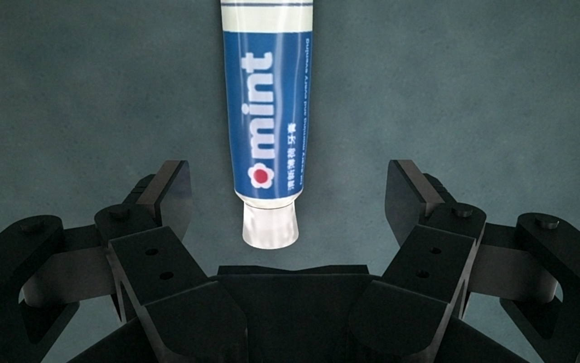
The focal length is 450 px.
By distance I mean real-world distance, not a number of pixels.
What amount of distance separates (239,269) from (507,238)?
67 millimetres

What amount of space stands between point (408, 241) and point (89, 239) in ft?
0.247

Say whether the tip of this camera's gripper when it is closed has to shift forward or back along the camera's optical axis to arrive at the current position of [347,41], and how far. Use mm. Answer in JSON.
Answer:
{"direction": "forward", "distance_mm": 76}

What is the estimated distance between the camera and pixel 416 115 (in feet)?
0.823

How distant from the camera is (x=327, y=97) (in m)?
0.245

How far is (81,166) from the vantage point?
0.255m

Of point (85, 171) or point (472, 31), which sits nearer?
point (472, 31)

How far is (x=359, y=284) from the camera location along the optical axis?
0.282 ft

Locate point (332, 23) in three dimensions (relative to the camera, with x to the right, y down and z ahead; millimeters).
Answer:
(22, -81, 229)

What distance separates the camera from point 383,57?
0.237m

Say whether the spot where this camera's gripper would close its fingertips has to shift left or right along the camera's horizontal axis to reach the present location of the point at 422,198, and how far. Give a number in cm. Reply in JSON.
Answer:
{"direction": "right", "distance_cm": 3.7}

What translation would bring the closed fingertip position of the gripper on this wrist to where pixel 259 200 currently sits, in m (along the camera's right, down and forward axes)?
(-0.015, 0.008, 0.070)

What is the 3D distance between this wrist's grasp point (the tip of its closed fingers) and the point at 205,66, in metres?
0.109

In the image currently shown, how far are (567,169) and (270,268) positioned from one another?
246mm

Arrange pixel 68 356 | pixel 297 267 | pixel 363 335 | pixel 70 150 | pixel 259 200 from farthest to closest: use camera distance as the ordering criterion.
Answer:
pixel 68 356 → pixel 297 267 → pixel 70 150 → pixel 259 200 → pixel 363 335

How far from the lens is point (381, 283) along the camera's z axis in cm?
7.3

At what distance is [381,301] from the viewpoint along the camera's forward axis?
0.068m

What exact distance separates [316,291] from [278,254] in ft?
0.665

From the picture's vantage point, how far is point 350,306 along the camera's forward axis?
0.080 meters

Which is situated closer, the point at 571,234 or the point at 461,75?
the point at 571,234

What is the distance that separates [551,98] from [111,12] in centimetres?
24.0

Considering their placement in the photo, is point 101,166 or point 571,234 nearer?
point 571,234

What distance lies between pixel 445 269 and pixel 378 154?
184 millimetres

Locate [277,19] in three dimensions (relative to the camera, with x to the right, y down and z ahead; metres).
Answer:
(-0.006, -0.072, 0.200)

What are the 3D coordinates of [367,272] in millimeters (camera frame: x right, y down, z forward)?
(16, 19, 91)

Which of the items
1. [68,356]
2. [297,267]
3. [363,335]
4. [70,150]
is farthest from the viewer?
[68,356]

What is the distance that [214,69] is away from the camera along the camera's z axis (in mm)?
236
